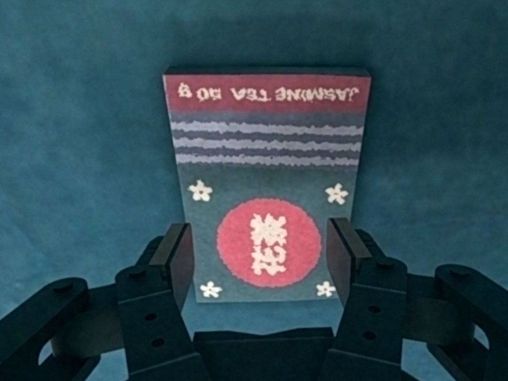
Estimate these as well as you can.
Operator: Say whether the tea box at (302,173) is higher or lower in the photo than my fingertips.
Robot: The tea box at (302,173) is higher in the photo.
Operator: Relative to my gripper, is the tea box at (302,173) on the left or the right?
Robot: Should be right.
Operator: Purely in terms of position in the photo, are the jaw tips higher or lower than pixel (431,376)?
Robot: In the photo, the jaw tips appear higher than pixel (431,376).
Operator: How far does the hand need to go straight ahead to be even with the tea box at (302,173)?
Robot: About 0.059 meters, forward only.
